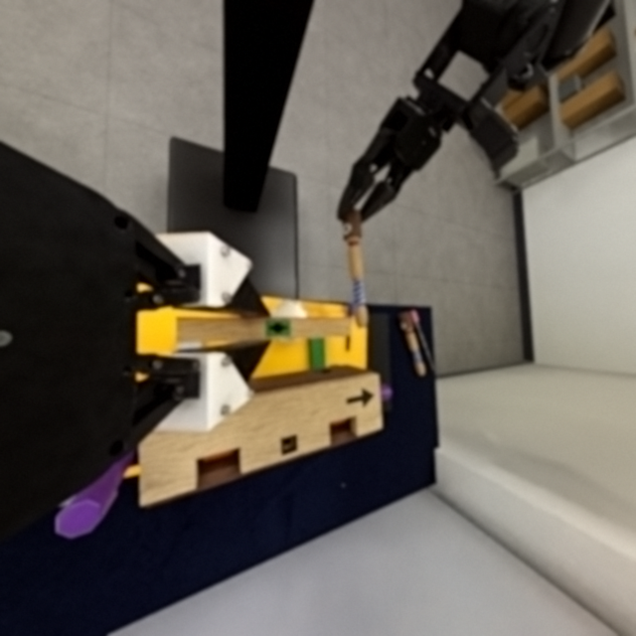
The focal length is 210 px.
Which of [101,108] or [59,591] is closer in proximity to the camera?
[59,591]

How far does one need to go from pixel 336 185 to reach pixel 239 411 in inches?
67.01

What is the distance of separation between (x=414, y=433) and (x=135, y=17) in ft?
7.643

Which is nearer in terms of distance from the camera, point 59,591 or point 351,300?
point 59,591

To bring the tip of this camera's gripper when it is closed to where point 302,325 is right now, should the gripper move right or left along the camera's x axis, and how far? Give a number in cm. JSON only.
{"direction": "right", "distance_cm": 4.9}

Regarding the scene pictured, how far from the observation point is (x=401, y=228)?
5.818 feet

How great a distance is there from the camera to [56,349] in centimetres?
4.9

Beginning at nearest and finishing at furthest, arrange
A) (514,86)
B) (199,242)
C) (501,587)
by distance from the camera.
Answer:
1. (199,242)
2. (514,86)
3. (501,587)

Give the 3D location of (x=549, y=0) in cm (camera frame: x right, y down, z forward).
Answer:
(21.0, -28.9, 18.9)

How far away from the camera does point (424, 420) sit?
2.317ft

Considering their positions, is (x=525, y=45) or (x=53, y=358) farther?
(x=525, y=45)

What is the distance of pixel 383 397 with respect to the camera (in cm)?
31.1

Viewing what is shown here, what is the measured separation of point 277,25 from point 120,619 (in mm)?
1113

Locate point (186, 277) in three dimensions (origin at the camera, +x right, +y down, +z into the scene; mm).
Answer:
(-69, -21, 109)

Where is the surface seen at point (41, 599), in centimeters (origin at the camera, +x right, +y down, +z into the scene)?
(-44.3, 45.1, 33.3)

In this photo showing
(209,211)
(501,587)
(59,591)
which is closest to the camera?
(59,591)

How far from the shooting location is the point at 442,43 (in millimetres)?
251

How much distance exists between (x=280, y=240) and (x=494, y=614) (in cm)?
127.2

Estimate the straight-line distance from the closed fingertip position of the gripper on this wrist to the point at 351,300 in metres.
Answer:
1.314

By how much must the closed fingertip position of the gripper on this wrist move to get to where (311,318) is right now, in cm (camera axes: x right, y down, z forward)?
(6.0, -1.2, 1.0)

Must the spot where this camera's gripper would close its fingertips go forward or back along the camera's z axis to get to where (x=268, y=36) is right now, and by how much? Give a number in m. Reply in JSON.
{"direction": "forward", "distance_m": 0.151}

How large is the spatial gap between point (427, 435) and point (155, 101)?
199.0cm

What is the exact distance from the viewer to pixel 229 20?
379 millimetres

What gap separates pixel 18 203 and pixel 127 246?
23mm

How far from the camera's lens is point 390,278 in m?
1.685

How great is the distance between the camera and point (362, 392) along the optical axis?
273mm

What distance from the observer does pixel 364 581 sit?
46.7 cm
